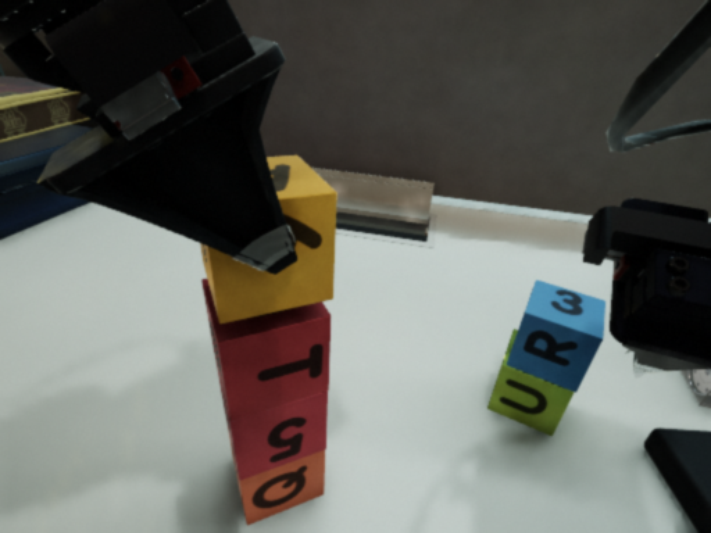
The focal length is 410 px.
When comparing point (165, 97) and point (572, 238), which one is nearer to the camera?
point (165, 97)

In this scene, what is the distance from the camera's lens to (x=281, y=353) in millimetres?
185

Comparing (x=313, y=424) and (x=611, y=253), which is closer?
(x=611, y=253)

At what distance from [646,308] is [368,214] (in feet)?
1.787

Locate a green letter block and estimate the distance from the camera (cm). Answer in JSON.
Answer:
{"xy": [549, 407], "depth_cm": 30.3}

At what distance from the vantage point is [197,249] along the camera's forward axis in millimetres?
522

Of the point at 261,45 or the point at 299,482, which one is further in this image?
the point at 299,482

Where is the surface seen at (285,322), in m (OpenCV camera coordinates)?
(-0.031, 0.025, 0.180)

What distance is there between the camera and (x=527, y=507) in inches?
10.53

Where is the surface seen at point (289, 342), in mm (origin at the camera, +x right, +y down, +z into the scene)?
(-30, 34, 183)

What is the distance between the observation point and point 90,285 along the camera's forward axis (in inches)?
17.50

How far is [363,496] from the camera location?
10.53 inches

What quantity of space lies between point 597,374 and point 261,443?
316mm

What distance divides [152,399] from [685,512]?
38.5 centimetres

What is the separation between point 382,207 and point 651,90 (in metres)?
0.584

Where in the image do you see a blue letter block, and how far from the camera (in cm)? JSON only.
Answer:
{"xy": [557, 357], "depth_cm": 28.3}

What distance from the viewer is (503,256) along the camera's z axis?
0.553 m

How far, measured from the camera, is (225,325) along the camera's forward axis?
17.6 cm

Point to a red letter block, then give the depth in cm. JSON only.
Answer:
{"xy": [299, 419], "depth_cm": 21.5}

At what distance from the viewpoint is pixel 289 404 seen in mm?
205
